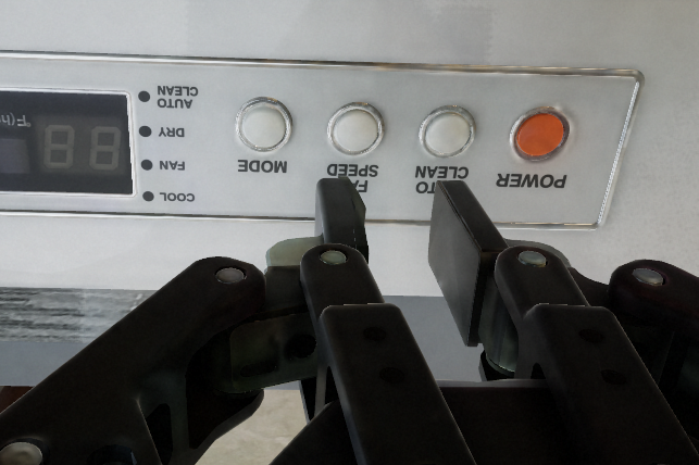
Is the spot at pixel column 601, row 59 positioned to the left or right of the gripper in this frame? Format: JSON

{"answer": "right"}

how far should the hand go to the side and up or down to be in front of the spot at pixel column 554, row 118
(Unit: cm) No need to be exact. Format: JSON Positive means right and down.

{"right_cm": 5, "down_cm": -1}

how much distance between gripper fingers and the spot at pixel column 502, row 71
(Unit: cm) No need to be exact. Format: JSON

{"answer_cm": 5}

From the end effector's own viewpoint, up or down to point at the spot at pixel column 601, row 59? Format: JSON

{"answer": "up"}

Tell me the distance between the camera and the spot at pixel column 601, row 59. (Unit: cm) No need to be exact. Format: JSON

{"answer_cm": 20}

